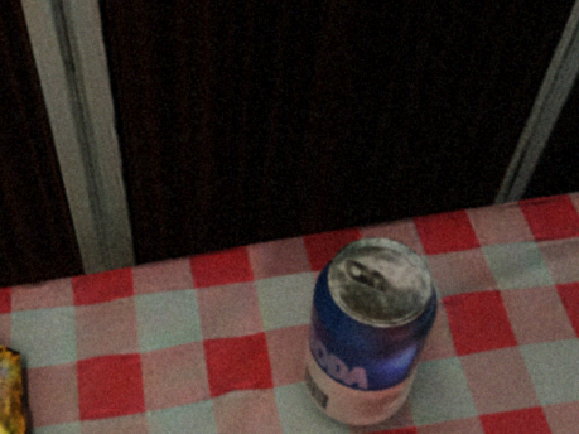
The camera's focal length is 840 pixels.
The camera is separated from the spot at pixel (563, 216) by 614 mm.
The spot at pixel (281, 367) lies at roughly 528 mm from the camera.
The actual distance between the spot at pixel (270, 360) and the spot at pixel (529, 304) is close to 177 mm.
The camera is separated from the spot at pixel (553, 382) by 533 mm.
